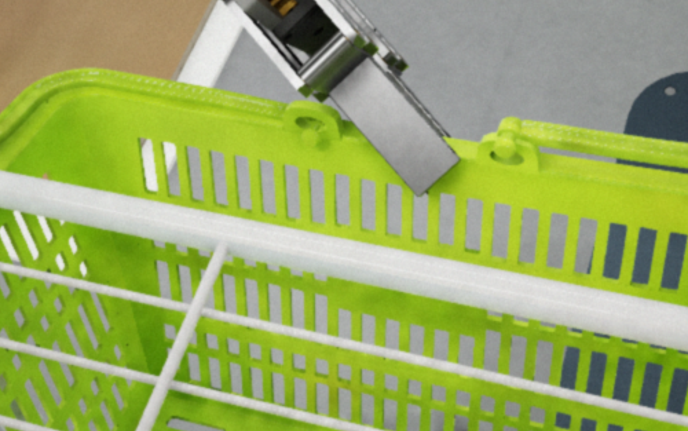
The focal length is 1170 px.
Assess if point x=650, y=112 is at a larger distance from the camera than the snack rack at x=533, y=291.
yes
depth from camera for point x=2, y=117
[cm] Tell me briefly.
51.1 centimetres from the camera.
Please report the distance between the lens and point x=252, y=44. [cm] Tell me briefly.
Around 167.7 centimetres.
Which object, point x=65, y=73 or point x=681, y=181, has more distance to the camera? Tell me briefly.
Farther: point x=65, y=73
